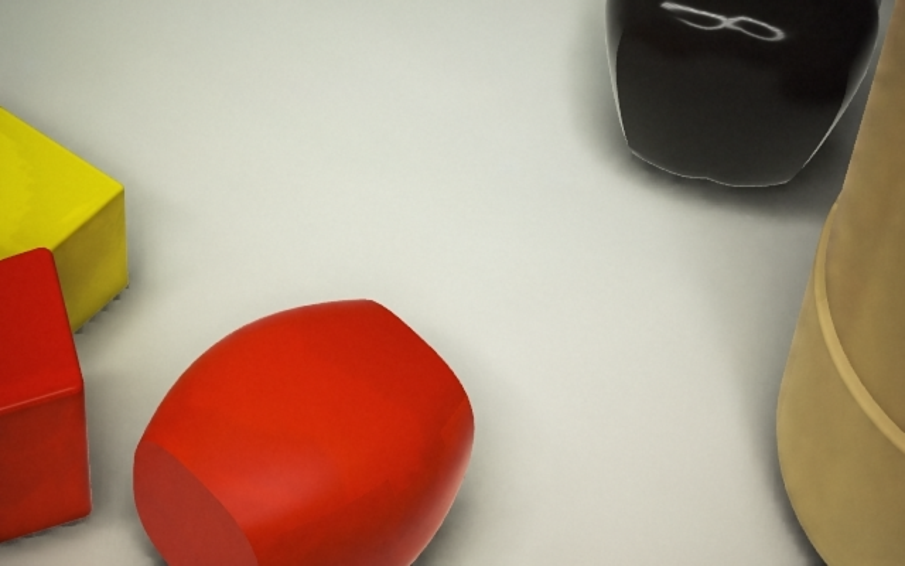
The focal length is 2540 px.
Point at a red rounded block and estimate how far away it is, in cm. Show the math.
Position in the image: (212, 476)
Edges: (144, 432), (473, 432)
Span in the image = 473 − 144 = 329 px
True span ≈ 5.5 cm
Depth = focal length × true span ÷ span in the image = 2540 × 5.5 ÷ 329 = 42.5 cm
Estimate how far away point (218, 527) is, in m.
0.413
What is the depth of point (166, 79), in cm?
51.9
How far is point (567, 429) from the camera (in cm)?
47.0
